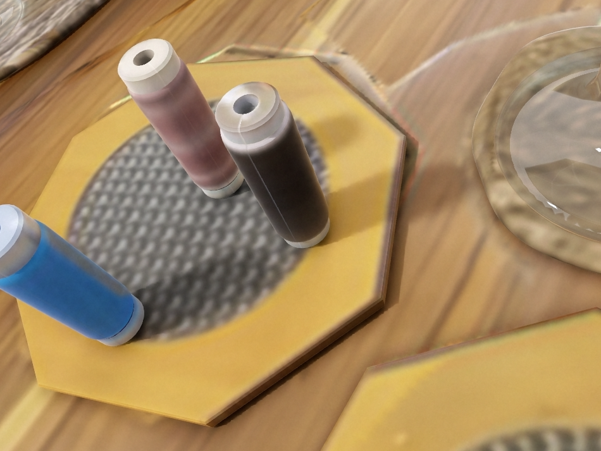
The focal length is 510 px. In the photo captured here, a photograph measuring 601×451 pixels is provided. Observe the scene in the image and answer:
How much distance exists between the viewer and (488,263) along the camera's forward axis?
0.139 m

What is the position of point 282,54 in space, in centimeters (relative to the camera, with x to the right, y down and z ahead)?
(-0.7, -7.1, 20.9)

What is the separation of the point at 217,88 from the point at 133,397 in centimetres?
11.9

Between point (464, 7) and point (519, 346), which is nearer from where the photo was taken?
point (519, 346)

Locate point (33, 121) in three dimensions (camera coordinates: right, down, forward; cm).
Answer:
(-12.2, -4.8, 23.1)

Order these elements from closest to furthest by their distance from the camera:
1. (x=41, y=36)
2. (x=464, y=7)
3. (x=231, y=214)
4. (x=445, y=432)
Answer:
(x=445, y=432), (x=231, y=214), (x=464, y=7), (x=41, y=36)

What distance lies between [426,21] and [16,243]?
6.43 inches

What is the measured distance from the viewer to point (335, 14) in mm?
213

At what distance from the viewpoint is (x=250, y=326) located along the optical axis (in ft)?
0.466

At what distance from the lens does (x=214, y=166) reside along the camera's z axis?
155 millimetres

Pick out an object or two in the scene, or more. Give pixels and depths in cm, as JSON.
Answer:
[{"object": "black thread spool", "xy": [264, 123], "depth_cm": 10.7}, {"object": "pink thread spool", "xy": [152, 89], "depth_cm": 12.8}, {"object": "blue thread spool", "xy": [6, 230], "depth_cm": 10.9}]

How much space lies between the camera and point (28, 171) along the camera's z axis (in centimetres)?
21.3

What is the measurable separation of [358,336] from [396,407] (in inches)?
0.89

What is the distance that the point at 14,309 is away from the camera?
0.575 feet

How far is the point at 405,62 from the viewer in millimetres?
188

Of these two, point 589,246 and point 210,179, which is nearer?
point 589,246

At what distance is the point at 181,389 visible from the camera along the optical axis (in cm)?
13.8

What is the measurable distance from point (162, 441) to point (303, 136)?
0.104 metres
